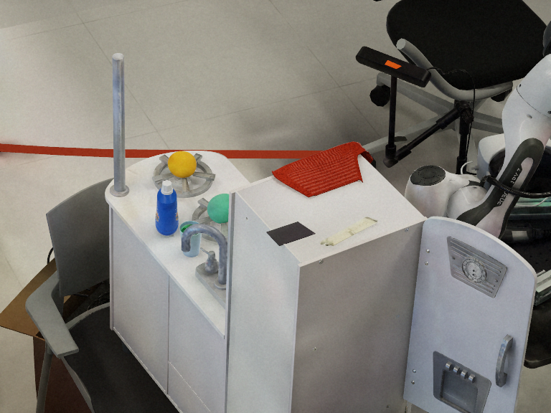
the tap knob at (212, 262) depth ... 14 feet
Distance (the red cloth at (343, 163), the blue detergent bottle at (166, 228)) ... 2 feet
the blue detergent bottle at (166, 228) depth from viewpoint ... 15 feet
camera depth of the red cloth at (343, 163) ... 14 feet
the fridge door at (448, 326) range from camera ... 14 feet
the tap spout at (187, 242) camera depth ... 14 feet
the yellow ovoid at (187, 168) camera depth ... 15 feet
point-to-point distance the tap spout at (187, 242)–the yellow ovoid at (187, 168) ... 1 foot
